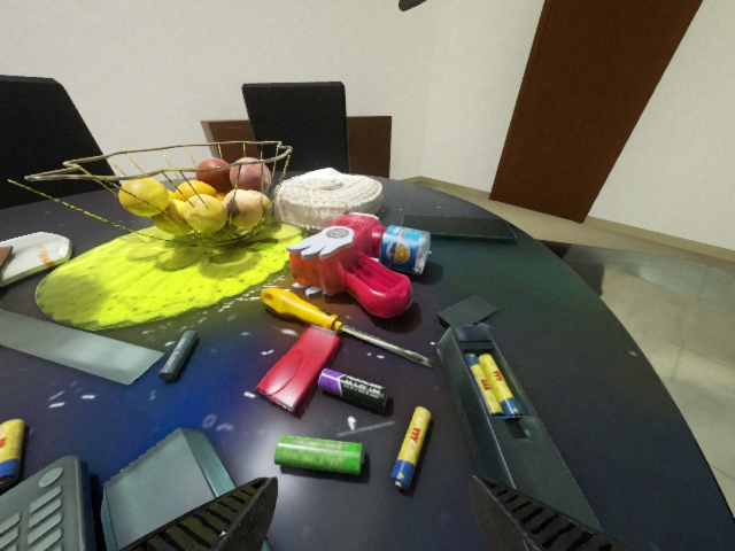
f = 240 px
* **farther of the wire fruit basket at column 46, row 177 and the slim dark remote at column 496, row 450:** the wire fruit basket
* **depth at the small dark battery at column 179, row 352:** 194 mm
* **dist the small dark battery at column 179, row 352 to the slim dark remote at column 496, row 450:** 235 mm
* **the yellow battery at column 403, row 474–the grey ruler at column 46, row 334 distance:** 339 mm
* **proximity winner the surface at column 115, row 520 vs the grey ruler at column 46, row 334:** the surface at column 115, row 520
